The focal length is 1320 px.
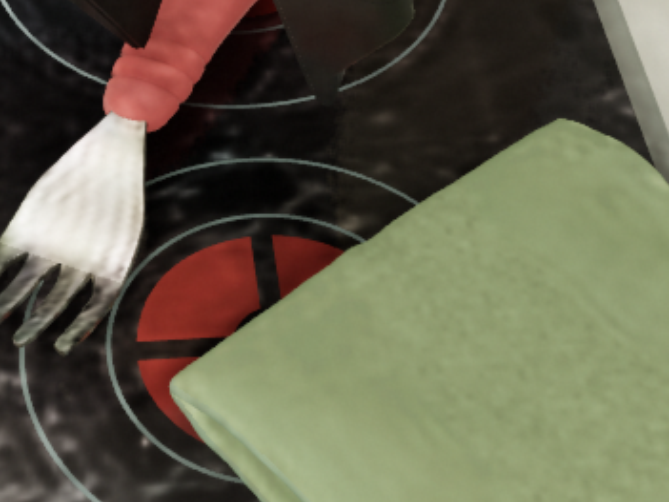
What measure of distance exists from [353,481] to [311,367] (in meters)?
0.024

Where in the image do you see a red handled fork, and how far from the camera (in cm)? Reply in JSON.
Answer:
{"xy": [63, 233], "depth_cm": 25.2}

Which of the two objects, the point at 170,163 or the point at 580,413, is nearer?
the point at 580,413

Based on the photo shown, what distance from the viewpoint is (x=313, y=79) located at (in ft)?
0.792

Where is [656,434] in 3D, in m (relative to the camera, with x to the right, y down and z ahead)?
(0.057, 0.032, 0.230)

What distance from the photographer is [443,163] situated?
0.275 metres

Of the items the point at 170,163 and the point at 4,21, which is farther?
the point at 4,21

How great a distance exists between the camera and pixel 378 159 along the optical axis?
274 millimetres

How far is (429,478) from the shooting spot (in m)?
0.220

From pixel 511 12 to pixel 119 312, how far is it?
0.122 meters

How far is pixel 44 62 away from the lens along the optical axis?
0.284 meters

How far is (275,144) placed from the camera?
0.274m

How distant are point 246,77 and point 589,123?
0.246 ft

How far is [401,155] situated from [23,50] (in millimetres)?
84

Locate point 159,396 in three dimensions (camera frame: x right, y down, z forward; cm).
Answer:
(-3.1, 2.6, 23.3)

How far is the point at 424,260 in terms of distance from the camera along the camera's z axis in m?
0.251

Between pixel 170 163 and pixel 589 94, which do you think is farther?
pixel 589 94

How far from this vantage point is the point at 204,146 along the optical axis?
272mm
